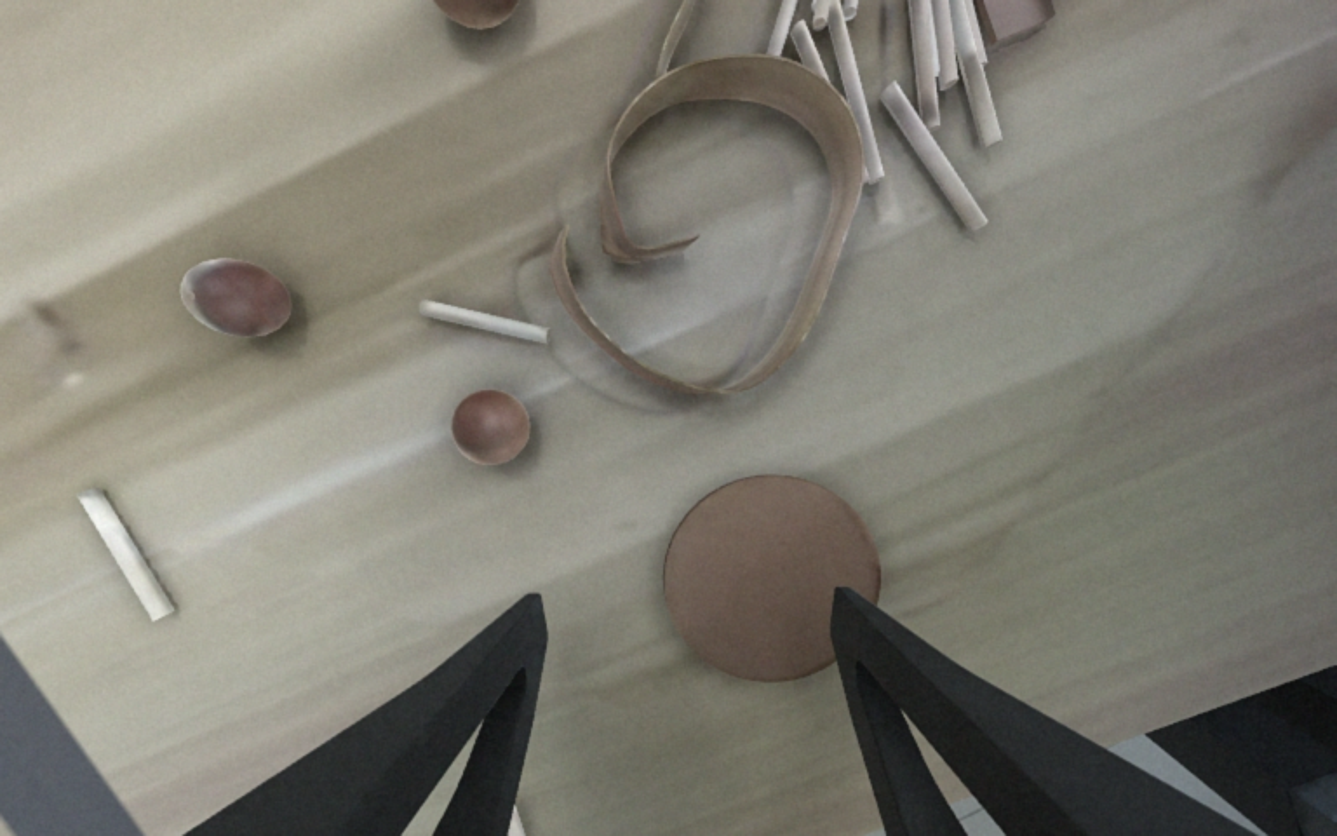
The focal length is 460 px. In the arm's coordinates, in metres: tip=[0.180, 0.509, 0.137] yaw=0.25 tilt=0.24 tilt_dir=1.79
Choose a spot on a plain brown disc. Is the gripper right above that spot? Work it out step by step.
Plain brown disc: at (751, 612)
Going straight down, the gripper lands at: (682, 527)
Error right in the image ≈ 0.023 m
Error up in the image ≈ -0.032 m
Image right, in the arm's axes = (cos(yaw), sin(yaw)) = (cos(0.25), sin(0.25)) = (0.969, 0.247)
Image up, in the arm's axes = (-sin(yaw), cos(yaw)) = (-0.247, 0.969)
Move = error right × image right + error up × image up = 0.023 × (0.969, 0.247) + (-0.032) × (-0.247, 0.969) = (0.030, -0.025) m
Goal = tip + move = (0.180, 0.509) + (0.030, -0.025) = (0.210, 0.484) m
Length of the move = √(0.030² + (-0.025)²) = 0.039 m
Lined up (within 0.02 m)? 0.039 ≥ 0.02, so no
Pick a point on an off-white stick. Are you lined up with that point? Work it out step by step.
Off-white stick: at (897, 108)
Going straight down, the gripper lands at: (682, 527)
Error right in the image ≈ 0.065 m
Error up in the image ≈ 0.127 m
Image right, in the arm's axes = (cos(yaw), sin(yaw)) = (cos(0.25), sin(0.25)) = (0.969, 0.247)
Image up, in the arm's axes = (-sin(yaw), cos(yaw)) = (-0.247, 0.969)
Move = error right × image right + error up × image up = 0.065 × (0.969, 0.247) + 0.127 × (-0.247, 0.969) = (0.032, 0.139) m
Goal = tip + move = (0.180, 0.509) + (0.032, 0.139) = (0.212, 0.648) m
Length of the move = √(0.032² + 0.139²) = 0.143 m
Lined up (within 0.02 m)? 0.143 ≥ 0.02, so no
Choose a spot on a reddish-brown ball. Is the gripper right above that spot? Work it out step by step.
Reddish-brown ball: at (242, 307)
Going straight down, the gripper lands at: (682, 527)
Error right in the image ≈ -0.123 m
Error up in the image ≈ 0.075 m
Image right, in the arm's axes = (cos(yaw), sin(yaw)) = (cos(0.25), sin(0.25)) = (0.969, 0.247)
Image up, in the arm's axes = (-sin(yaw), cos(yaw)) = (-0.247, 0.969)
Move = error right × image right + error up × image up = -0.123 × (0.969, 0.247) + 0.075 × (-0.247, 0.969) = (-0.138, 0.042) m
Goal = tip + move = (0.180, 0.509) + (-0.138, 0.042) = (0.042, 0.551) m
Length of the move = √((-0.138)² + 0.042²) = 0.144 m
Lined up (within 0.02 m)? 0.144 ≥ 0.02, so no
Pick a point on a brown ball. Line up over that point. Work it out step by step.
Brown ball: at (484, 413)
Going straight down, the gripper lands at: (682, 527)
Error right in the image ≈ -0.057 m
Error up in the image ≈ 0.042 m
Image right, in the arm's axes = (cos(yaw), sin(yaw)) = (cos(0.25), sin(0.25)) = (0.969, 0.247)
Image up, in the arm's axes = (-sin(yaw), cos(yaw)) = (-0.247, 0.969)
Move = error right × image right + error up × image up = -0.057 × (0.969, 0.247) + 0.042 × (-0.247, 0.969) = (-0.066, 0.027) m
Goal = tip + move = (0.180, 0.509) + (-0.066, 0.027) = (0.114, 0.536) m
Length of the move = √((-0.066)² + 0.027²) = 0.071 m
Lined up to begin with (within 0.02 m)? 0.071 ≥ 0.02, so no
